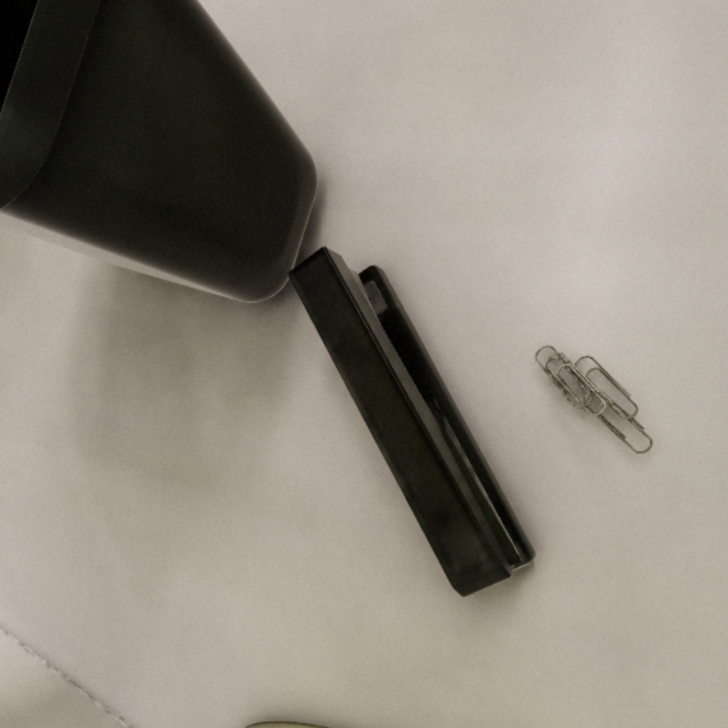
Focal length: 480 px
Question: Let me check the distance from the spot at 368,12 to the black stapler at 433,468. In cm, please.
Answer: 28.3 centimetres

Question: Does the black stapler at 433,468 lie farther from the camera than the spot at 196,535? Reply YES or NO.
Answer: NO

Question: If you stretched a string from the spot at 196,535 straight to the spot at 720,327, how long would it be, in cm?
Answer: 30.0 centimetres

Question: Need depth of the spot at 448,391 from the camera. In cm, please.
Answer: 24.2 centimetres

Question: I want the one farther from the camera, the spot at 247,40 or the spot at 720,327.
Answer: the spot at 247,40

